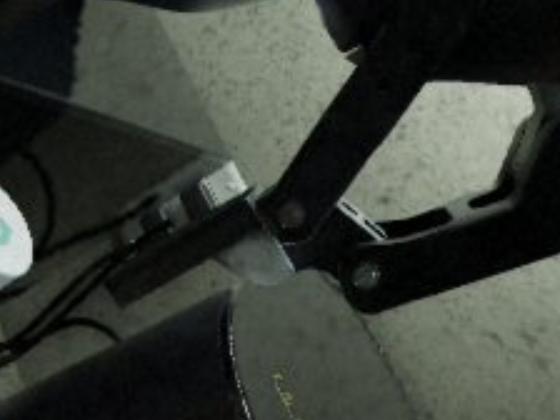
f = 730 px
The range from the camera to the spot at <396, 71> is 13.1 cm.
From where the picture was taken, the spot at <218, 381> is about 29.8 cm away.
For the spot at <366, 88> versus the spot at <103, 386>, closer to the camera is the spot at <366, 88>.
